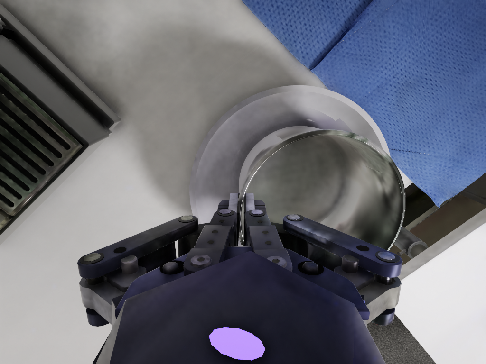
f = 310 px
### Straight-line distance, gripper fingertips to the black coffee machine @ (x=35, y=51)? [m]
0.180

